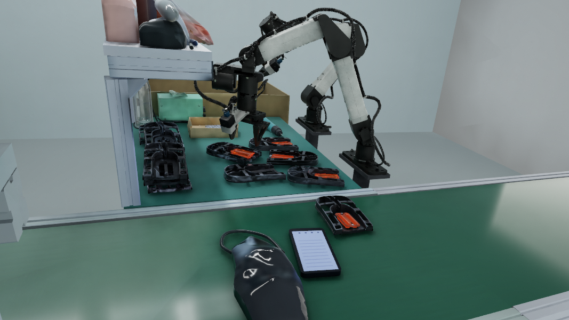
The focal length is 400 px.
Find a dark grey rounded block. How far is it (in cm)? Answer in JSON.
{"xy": [163, 37], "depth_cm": 80.1}
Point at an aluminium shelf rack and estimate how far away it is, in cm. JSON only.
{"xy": [198, 60], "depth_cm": 84.1}
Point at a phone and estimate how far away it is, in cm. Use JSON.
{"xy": [319, 249], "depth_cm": 82.9}
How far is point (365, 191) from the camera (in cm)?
115.2
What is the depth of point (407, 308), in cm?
71.0
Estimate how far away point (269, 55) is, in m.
1.113
